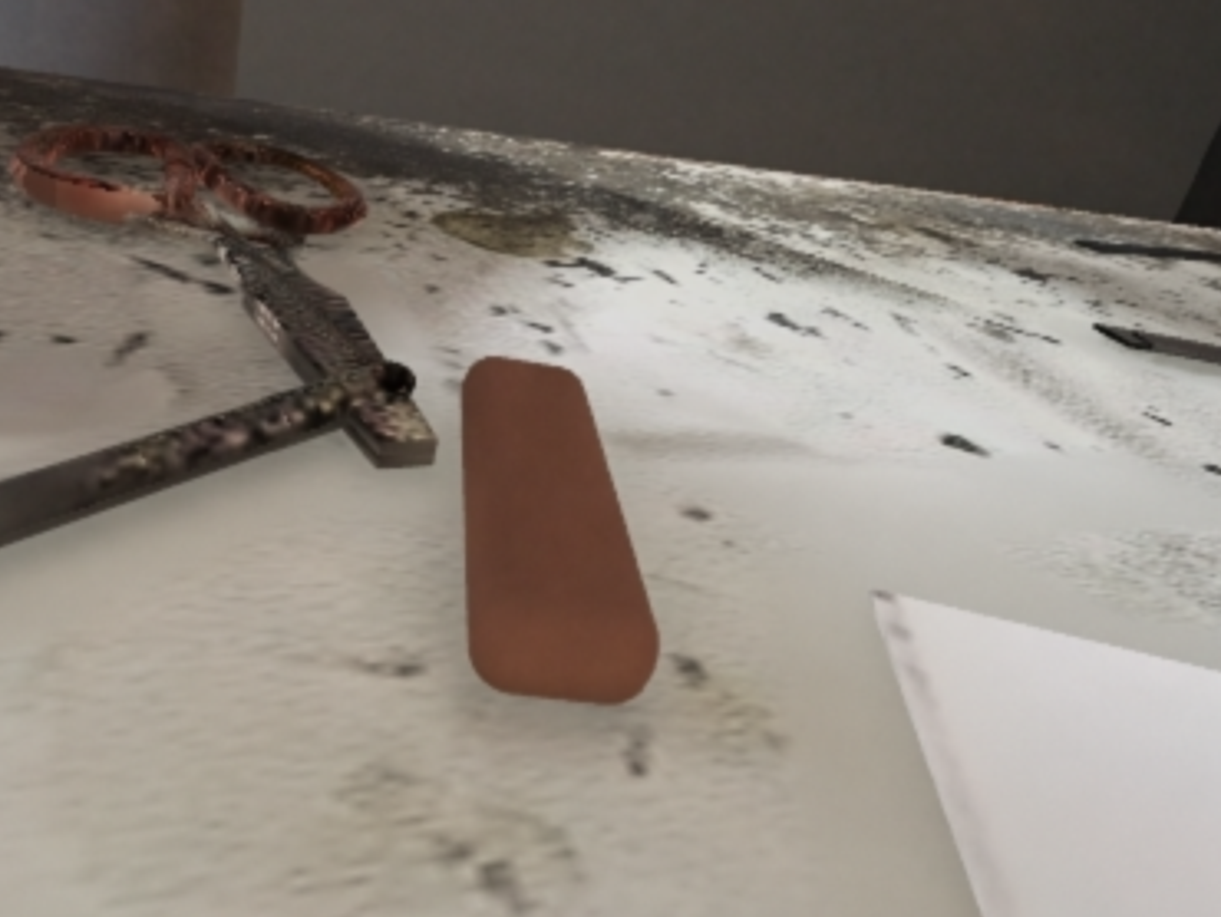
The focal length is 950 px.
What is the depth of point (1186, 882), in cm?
10.9
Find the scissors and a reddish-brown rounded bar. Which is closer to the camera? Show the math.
Scissors: pixel (163, 209), depth ≈ 24.2 cm
Reddish-brown rounded bar: pixel (598, 634), depth ≈ 11.3 cm
Depths: 11.3 < 24.2
Closer to the camera: reddish-brown rounded bar
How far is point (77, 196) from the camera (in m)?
0.23
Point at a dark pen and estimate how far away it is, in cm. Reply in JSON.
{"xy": [166, 453], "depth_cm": 13.9}
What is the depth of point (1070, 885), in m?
0.11
